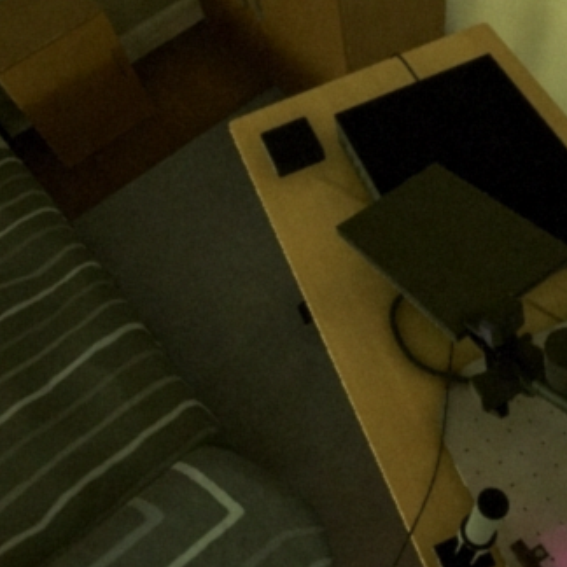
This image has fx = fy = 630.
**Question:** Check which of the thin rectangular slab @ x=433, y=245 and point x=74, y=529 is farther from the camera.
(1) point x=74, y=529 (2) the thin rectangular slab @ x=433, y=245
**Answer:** 1

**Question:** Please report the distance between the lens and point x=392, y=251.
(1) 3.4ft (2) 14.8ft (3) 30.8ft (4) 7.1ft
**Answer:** 1

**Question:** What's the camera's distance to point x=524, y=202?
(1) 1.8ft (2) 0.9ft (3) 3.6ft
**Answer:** 3

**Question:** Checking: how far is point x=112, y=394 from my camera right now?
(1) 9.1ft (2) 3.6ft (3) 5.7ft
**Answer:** 3

